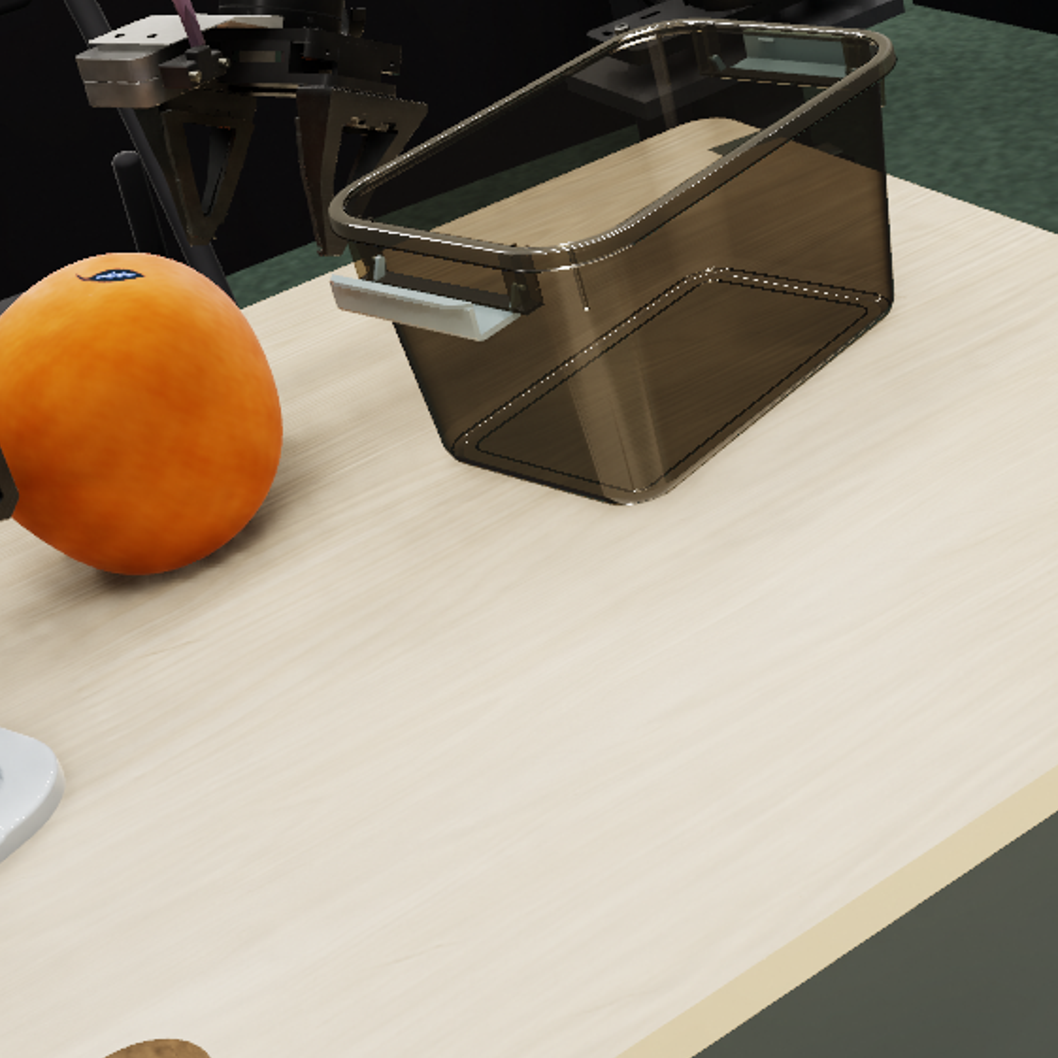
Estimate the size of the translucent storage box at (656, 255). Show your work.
True size: about 23.1 cm
Endpoints: (419, 388), (882, 130)
Apparent size = sqrt((882 - 419)^2 + (388 - 130)^2) = 530 px
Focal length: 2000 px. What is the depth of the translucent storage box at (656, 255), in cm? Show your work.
Distance from the camera = focal length * true size / apparent size = 2000 * 23.1 / 530 = 87.2 cm
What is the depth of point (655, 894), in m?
0.62
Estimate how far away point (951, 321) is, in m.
0.92
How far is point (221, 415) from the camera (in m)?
0.83
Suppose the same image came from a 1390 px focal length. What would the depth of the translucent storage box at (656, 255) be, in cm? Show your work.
Distance from the camera = focal length * true size / apparent size = 1390 * 23.1 / 530 = 60.6 cm
